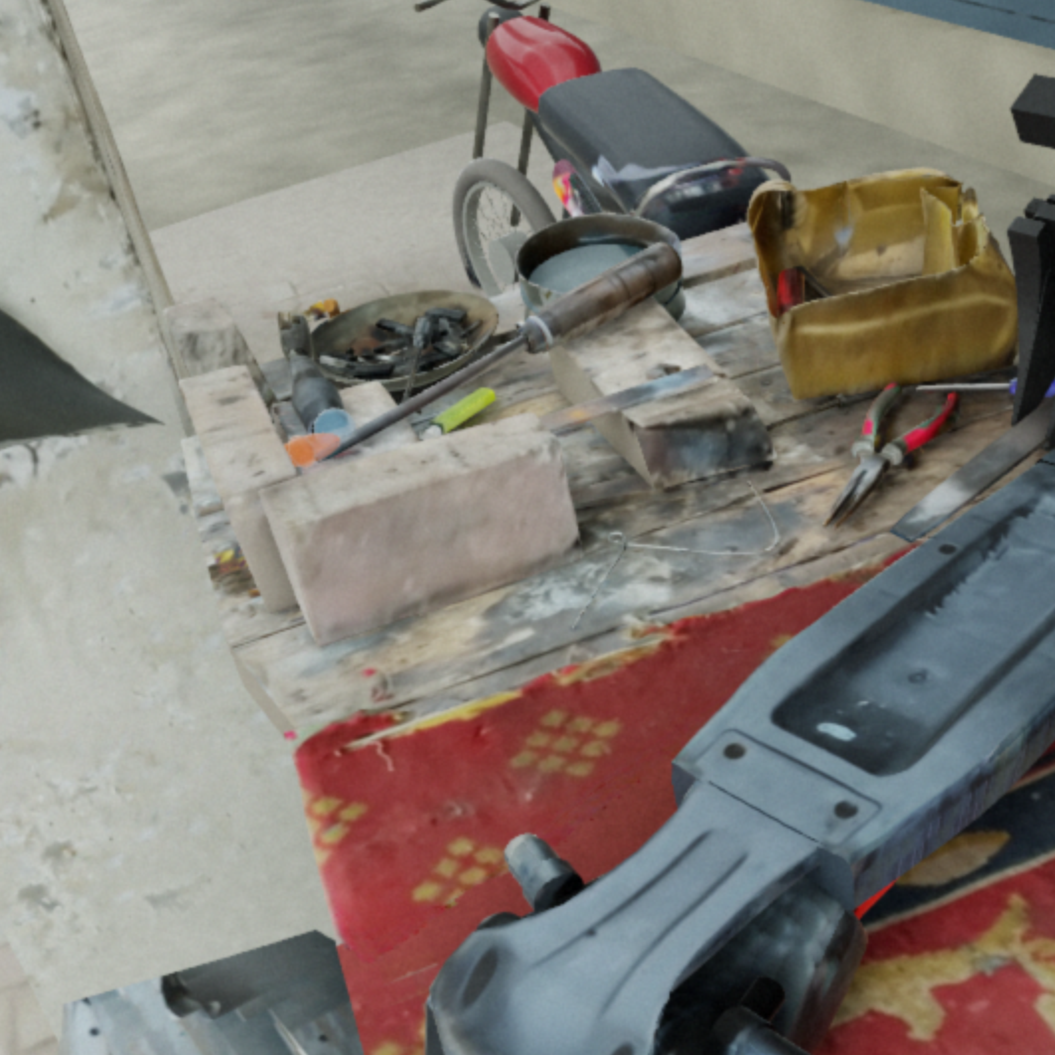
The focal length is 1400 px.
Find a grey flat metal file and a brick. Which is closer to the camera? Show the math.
Grey flat metal file: pixel (1034, 434), depth ~ 81.4 cm
Brick: pixel (392, 555), depth ~ 95.3 cm
Comparison: 81.4 < 95.3
Answer: grey flat metal file
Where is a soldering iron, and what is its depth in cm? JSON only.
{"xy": [583, 314], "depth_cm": 114.7}
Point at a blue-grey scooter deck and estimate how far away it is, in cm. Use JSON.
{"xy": [678, 1018], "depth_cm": 61.1}
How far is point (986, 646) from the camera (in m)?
0.758
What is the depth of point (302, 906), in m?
1.684
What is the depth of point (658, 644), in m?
0.925
